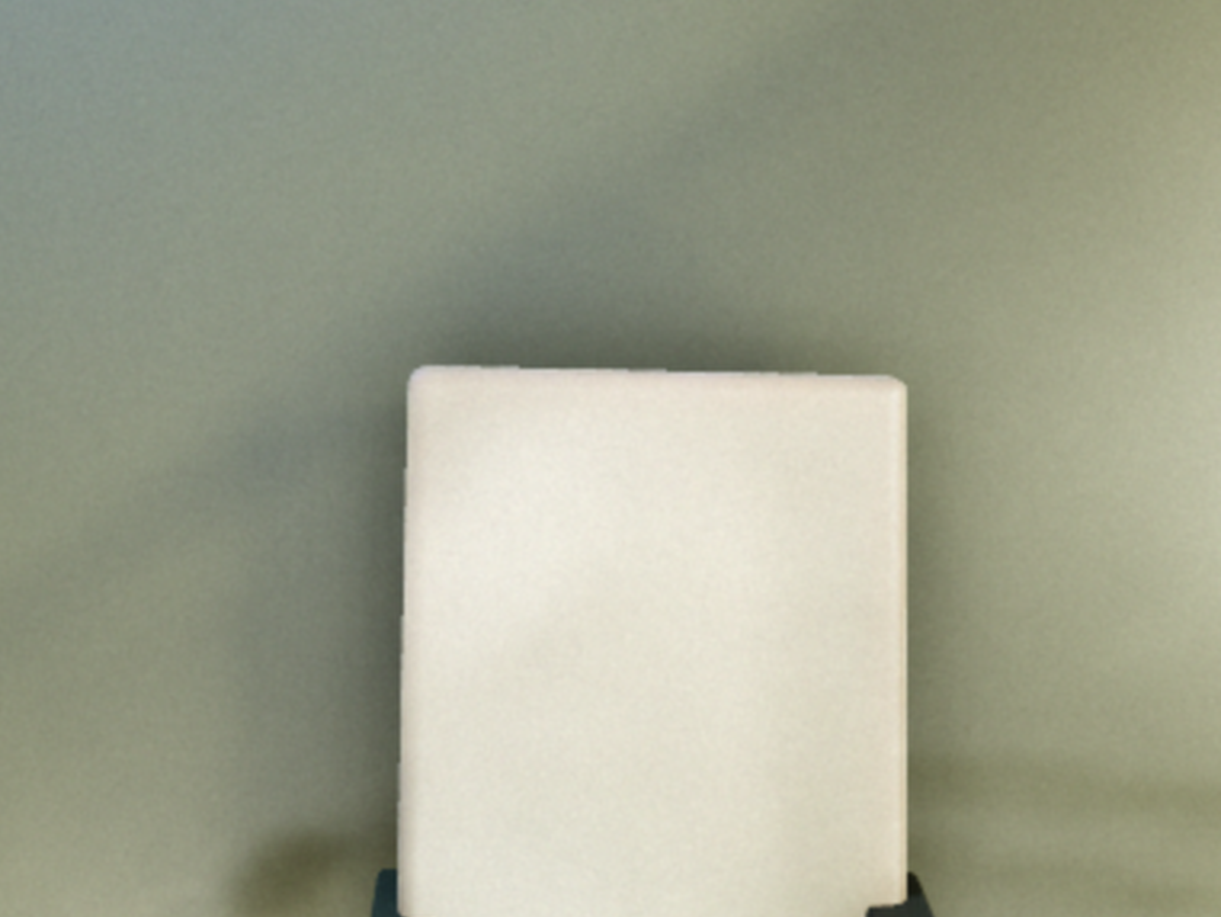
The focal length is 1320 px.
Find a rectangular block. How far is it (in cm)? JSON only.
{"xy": [700, 828], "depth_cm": 13.1}
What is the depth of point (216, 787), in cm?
15.8
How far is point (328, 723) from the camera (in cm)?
15.9
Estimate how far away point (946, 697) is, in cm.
16.0
